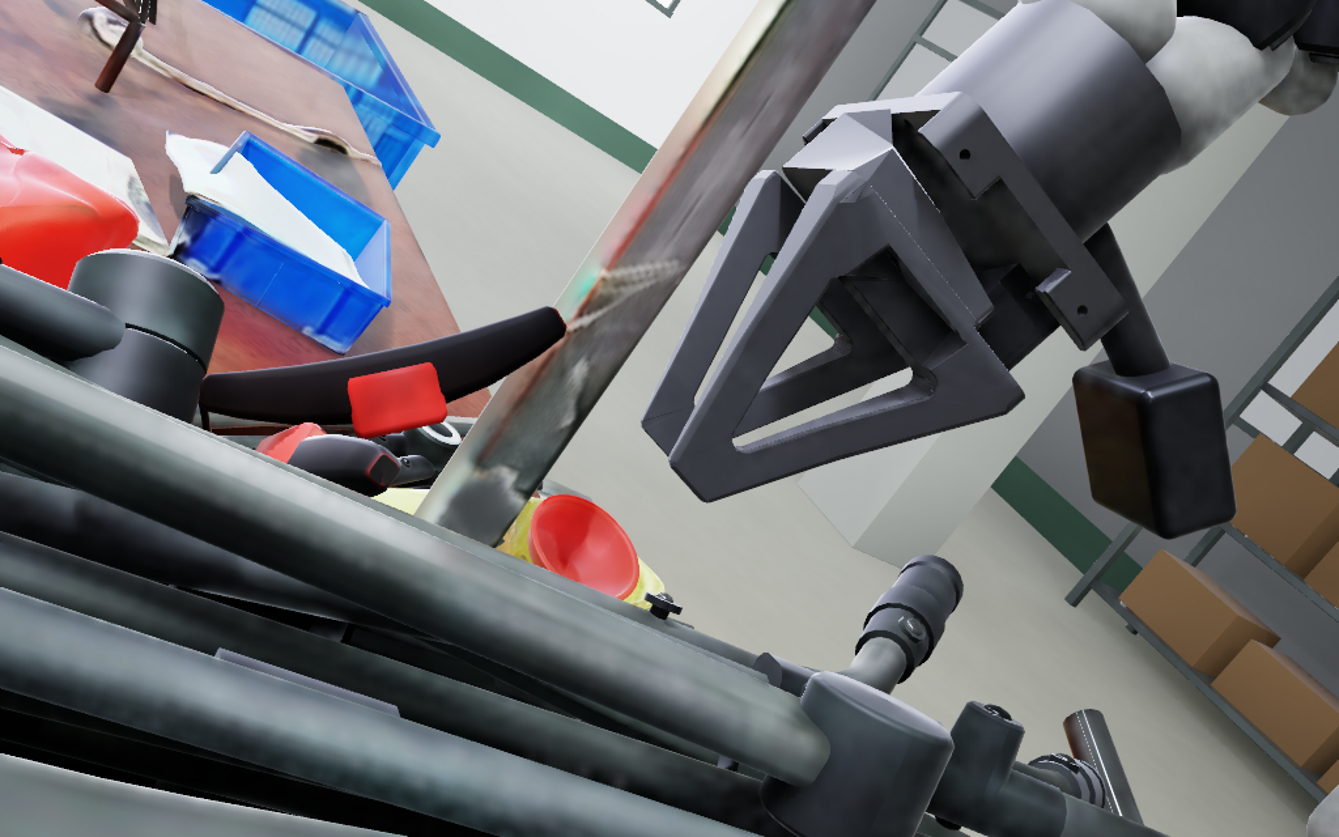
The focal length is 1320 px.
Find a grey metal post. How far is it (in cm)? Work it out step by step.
Location: (477, 509)
Edge pixels: (604, 229), (680, 282)
Size in pixels = √((680 − 604)² + (282 − 229)²) = 93 px
Real size ≈ 4.3 cm
Depth = focal length × real size ÷ size in pixels = 1320 × 4.3 ÷ 93 = 61.0 cm
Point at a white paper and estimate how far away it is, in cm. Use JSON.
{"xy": [192, 157], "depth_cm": 144.1}
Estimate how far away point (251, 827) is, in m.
0.19
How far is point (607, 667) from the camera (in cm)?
30.4
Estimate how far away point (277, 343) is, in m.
1.32
